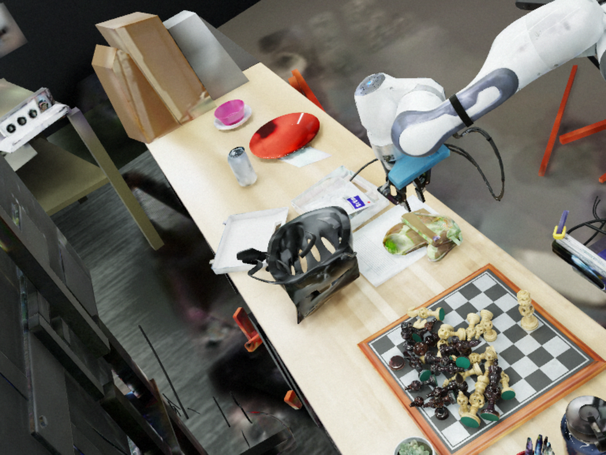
Question: What depth does the camera see the black cycle helmet located at column 322, row 219 at? Answer in meters.
Answer: 1.75

Question: How far back from the lens is the red plate located at column 280, row 141? Answer in meters.
Answer: 2.34

Question: The spot at column 595, row 444 closer than the leaning cartons located at column 141, row 99?
Answer: Yes.

Question: need distance the black cycle helmet located at column 322, row 219 to the upright carton located at column 162, row 73
Answer in meters.
Answer: 1.12

Question: So how far away from us is the upright carton located at column 162, row 73 in this picture? Answer in meters.
Answer: 2.53

Question: So how far away from us is the spot at column 505, row 415 in this picture? Answer in meters.
Answer: 1.30

Question: What's the range from the camera to the spot at column 215, row 210? Answer in meters.
Answer: 2.16

